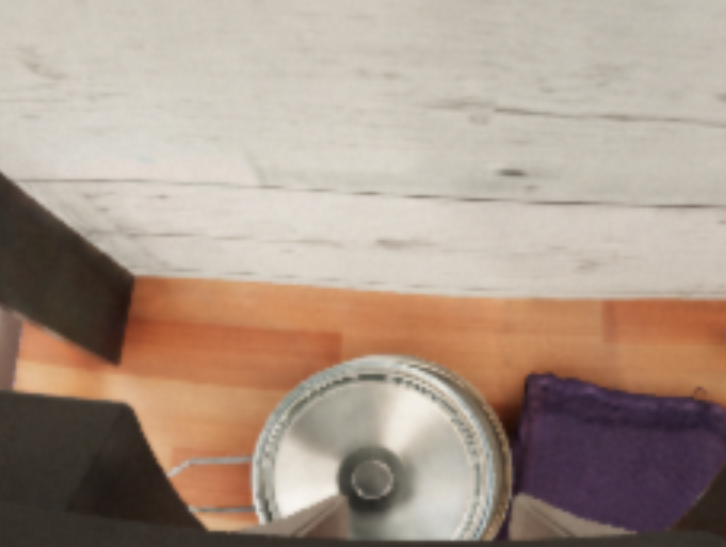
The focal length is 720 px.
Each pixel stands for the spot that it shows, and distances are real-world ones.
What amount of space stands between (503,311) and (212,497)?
0.504 ft

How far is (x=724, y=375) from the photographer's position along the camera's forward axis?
0.298 meters

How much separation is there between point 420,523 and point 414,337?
0.084m

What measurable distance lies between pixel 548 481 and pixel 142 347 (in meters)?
0.191

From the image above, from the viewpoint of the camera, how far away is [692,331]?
12.02 inches

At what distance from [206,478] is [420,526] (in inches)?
3.91

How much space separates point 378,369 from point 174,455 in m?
0.105

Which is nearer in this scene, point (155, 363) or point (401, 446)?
point (401, 446)

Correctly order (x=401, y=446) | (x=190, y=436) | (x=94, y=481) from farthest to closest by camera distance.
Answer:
(x=190, y=436), (x=401, y=446), (x=94, y=481)

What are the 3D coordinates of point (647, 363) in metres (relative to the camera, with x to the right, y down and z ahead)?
(0.127, 0.042, 0.304)

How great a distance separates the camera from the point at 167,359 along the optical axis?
32.1 centimetres

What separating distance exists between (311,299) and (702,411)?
0.595ft

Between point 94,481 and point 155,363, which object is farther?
point 155,363

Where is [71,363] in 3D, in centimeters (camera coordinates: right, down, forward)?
(-13.9, 4.4, 32.4)

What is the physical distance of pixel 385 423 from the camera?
278 millimetres

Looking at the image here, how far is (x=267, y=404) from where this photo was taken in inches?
12.30

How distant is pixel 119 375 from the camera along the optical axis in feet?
1.052

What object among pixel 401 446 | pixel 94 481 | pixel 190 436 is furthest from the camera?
pixel 190 436

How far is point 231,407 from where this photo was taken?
0.313 m

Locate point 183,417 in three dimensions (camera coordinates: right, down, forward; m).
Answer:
(-0.081, 0.066, 0.313)

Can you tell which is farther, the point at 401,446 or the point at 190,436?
the point at 190,436

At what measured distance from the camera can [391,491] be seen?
269 millimetres

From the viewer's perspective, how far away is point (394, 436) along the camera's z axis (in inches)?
10.85
